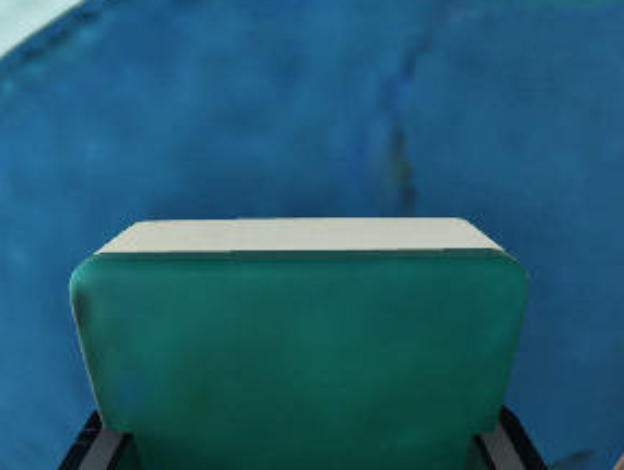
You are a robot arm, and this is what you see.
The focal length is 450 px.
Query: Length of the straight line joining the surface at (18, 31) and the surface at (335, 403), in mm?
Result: 98mm
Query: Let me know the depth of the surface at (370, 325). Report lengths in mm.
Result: 66mm
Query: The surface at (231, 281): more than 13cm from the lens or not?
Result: nope
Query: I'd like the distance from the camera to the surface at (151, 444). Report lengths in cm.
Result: 7.3cm
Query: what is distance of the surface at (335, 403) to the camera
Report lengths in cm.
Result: 7.0cm
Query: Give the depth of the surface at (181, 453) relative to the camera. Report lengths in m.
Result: 0.074m
